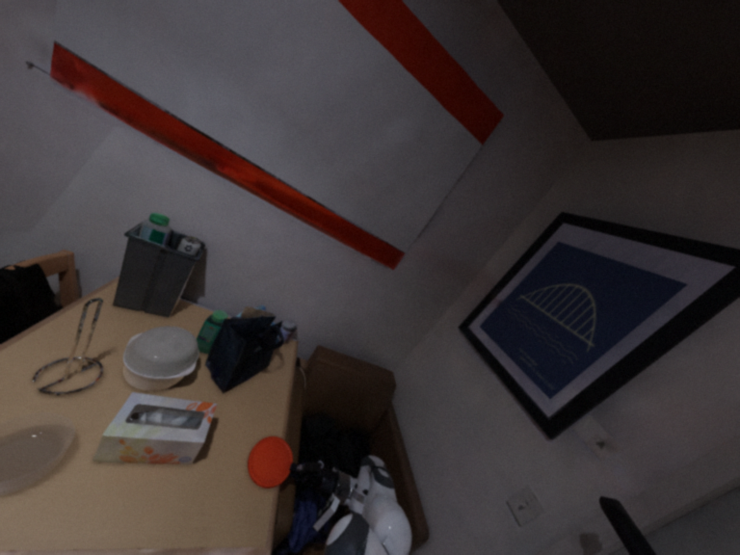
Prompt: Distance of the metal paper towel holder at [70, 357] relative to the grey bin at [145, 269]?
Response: 36.3 cm

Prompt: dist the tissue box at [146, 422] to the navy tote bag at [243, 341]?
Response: 31.8 cm

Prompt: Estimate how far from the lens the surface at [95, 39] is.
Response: 75.2 cm

